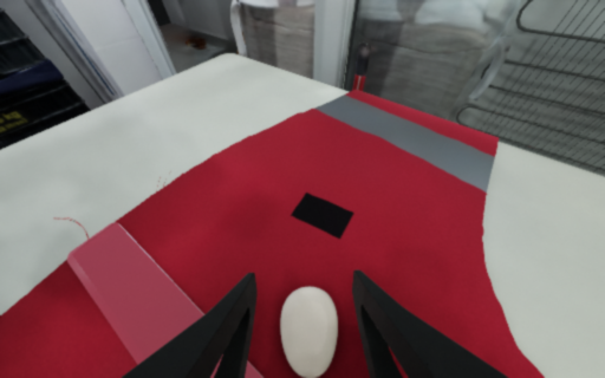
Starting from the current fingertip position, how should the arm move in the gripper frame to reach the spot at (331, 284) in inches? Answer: Should be 1in to the right, 1in down and 1in forward.
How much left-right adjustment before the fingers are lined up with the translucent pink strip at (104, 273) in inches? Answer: It comes to 5in to the left.
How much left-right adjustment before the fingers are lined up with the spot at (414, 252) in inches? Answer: Best guess: 3in to the right.
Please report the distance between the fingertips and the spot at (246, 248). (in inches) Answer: That's about 2in.
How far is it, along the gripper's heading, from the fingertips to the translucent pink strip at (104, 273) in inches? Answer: Something like 1in.
